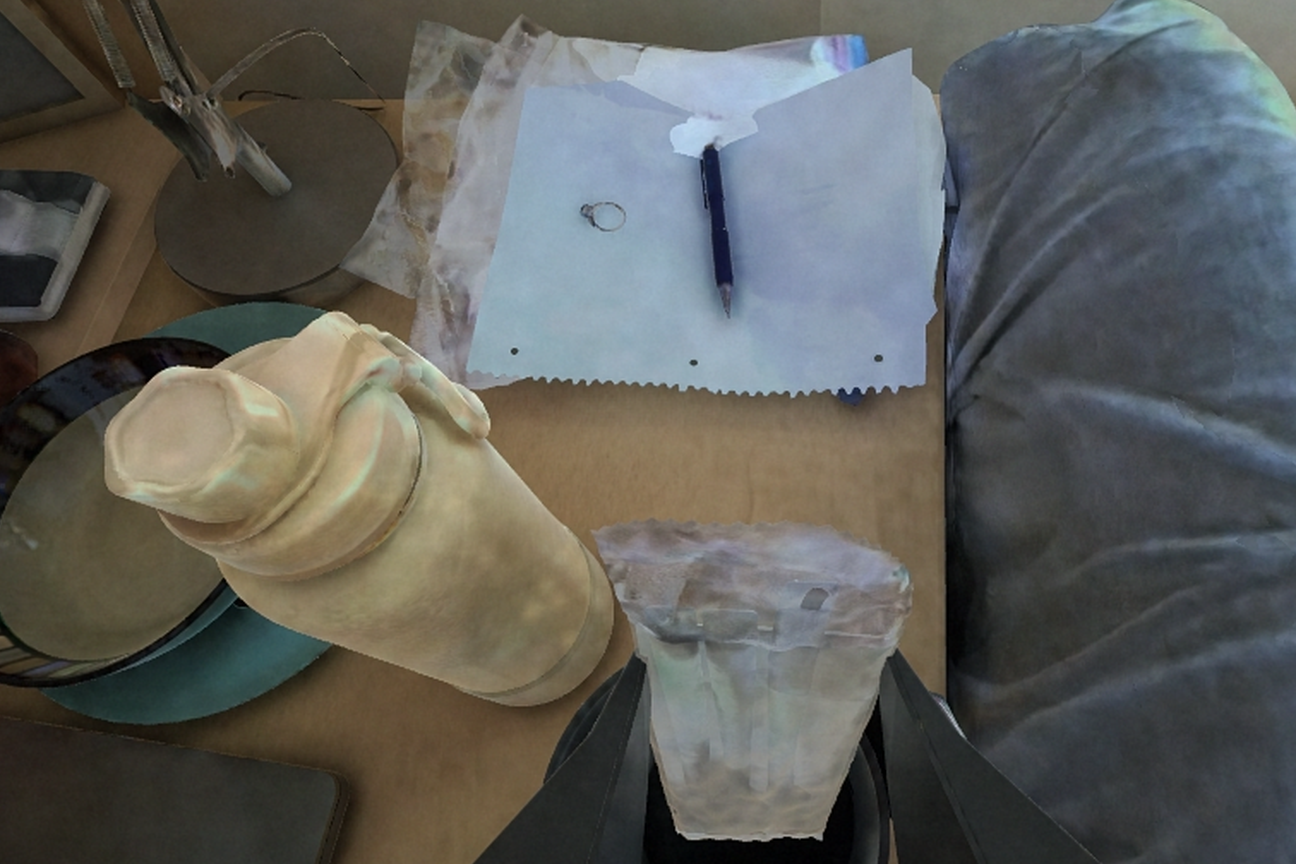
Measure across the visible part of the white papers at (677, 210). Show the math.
True size ≈ 27.6 cm
Endpoints: (506, 198), (942, 231)
Size in pixels = √((942 − 506)² + (231 − 198)²) = 437 px
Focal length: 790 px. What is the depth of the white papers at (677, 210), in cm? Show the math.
Depth = focal length × true size ÷ size in pixels = 790 × 27.6 ÷ 437 = 49.9 cm
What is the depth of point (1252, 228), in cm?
30.0
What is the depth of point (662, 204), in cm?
52.2
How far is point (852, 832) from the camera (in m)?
0.345
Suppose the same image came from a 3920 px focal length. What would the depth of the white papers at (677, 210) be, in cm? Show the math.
Depth = focal length × true size ÷ size in pixels = 3920 × 27.6 ÷ 437 = 247.6 cm
